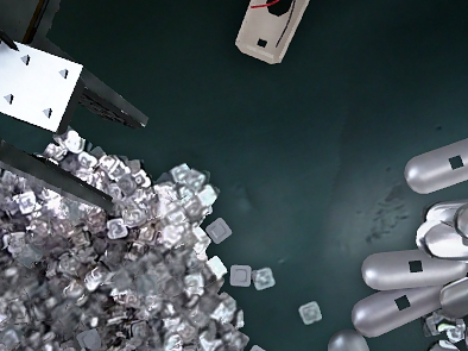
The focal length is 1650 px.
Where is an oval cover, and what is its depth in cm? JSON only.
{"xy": [432, 232], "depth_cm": 83.5}
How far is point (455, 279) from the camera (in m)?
0.83
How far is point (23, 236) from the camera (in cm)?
82.6
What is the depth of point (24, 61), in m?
0.62
